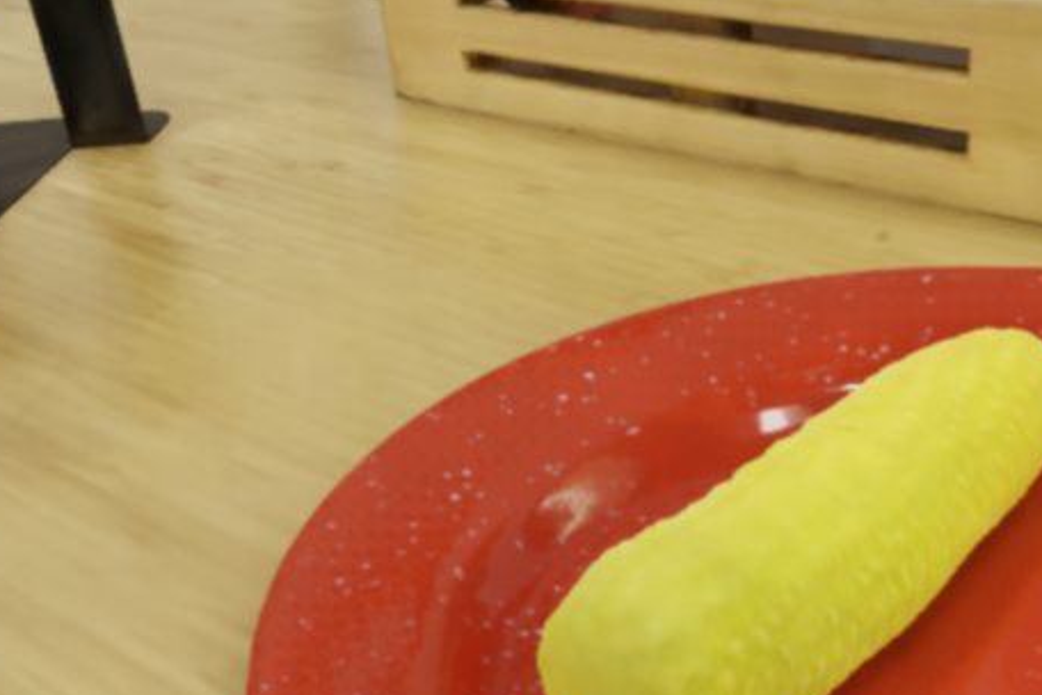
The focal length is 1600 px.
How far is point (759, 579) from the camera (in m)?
0.274
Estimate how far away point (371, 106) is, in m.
0.652
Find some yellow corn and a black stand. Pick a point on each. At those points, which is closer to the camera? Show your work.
Yellow corn: at (787, 600), depth ≈ 27.4 cm
Black stand: at (87, 21), depth ≈ 63.3 cm
Compare the depths: 27.4 < 63.3
Answer: yellow corn
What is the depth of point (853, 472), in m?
0.298
